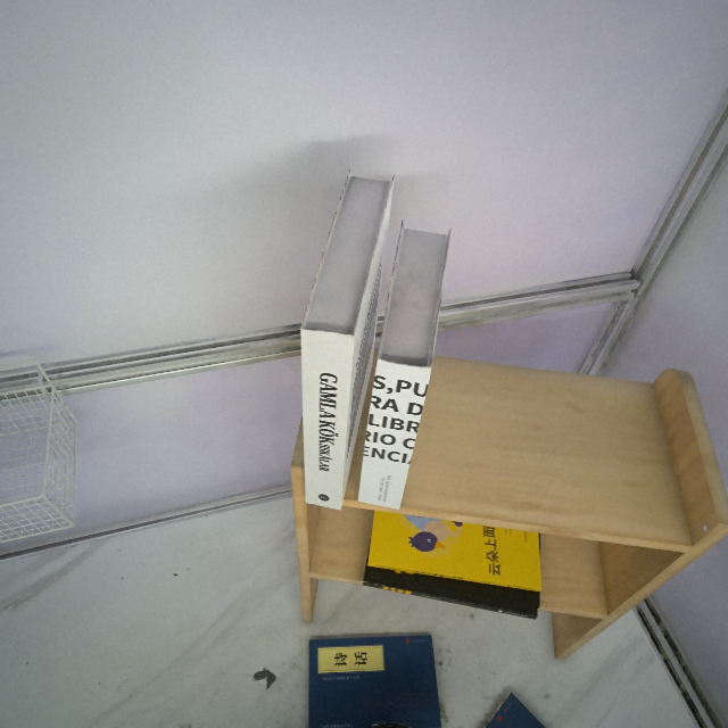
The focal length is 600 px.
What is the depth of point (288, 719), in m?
0.831
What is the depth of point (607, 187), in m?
0.733
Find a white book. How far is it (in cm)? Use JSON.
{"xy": [396, 398], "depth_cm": 44.3}
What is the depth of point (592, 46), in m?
0.579
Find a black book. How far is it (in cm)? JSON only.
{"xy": [473, 596], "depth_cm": 71.9}
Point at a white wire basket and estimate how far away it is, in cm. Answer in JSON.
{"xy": [14, 364], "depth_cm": 65.0}
